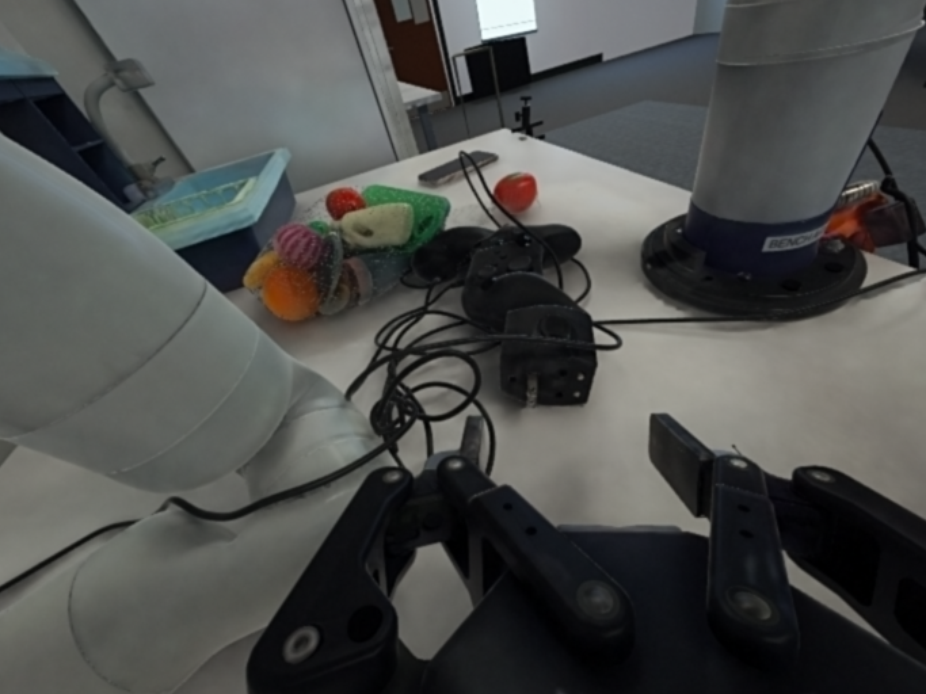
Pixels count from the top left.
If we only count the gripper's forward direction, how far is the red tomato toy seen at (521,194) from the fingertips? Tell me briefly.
Roughly 32.8 cm.
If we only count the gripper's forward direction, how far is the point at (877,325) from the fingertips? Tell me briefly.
Roughly 9.7 cm.
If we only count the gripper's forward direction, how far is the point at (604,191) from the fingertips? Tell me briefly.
Roughly 36.9 cm.
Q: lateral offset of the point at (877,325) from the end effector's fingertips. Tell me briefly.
For the point at (877,325): 23.1 cm to the right.
